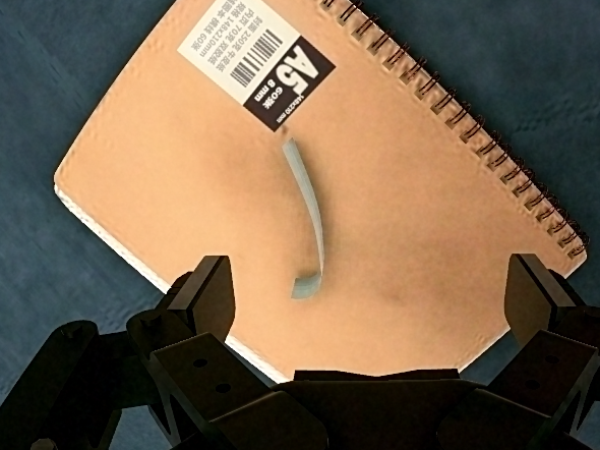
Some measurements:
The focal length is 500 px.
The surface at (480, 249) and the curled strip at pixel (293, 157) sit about 4 inches from each other.
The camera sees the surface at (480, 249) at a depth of 8 inches.
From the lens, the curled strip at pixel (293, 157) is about 8 inches away.
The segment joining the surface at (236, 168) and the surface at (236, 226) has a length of 1 inch.
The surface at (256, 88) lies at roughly 8 inches from the camera.
